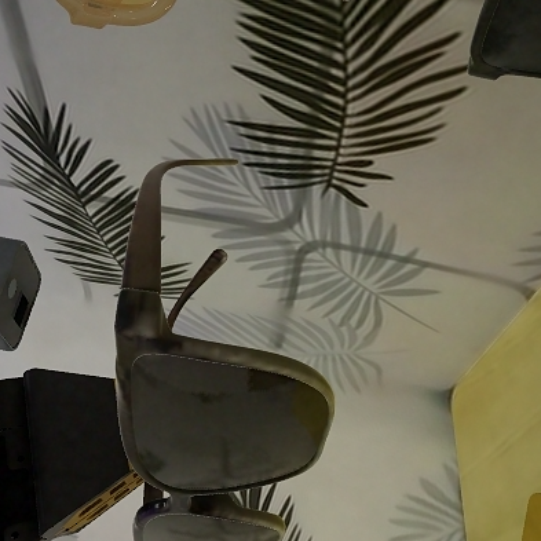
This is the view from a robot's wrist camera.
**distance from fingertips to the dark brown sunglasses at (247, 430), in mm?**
32

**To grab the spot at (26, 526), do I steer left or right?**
left

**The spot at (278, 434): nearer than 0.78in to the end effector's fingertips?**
nope

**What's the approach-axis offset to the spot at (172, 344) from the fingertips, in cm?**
2.3

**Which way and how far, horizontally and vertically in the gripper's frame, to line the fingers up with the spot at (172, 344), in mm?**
left: 14, up: 21

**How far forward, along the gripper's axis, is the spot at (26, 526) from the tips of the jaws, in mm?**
75

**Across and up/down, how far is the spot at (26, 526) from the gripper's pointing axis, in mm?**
left: 77, down: 79

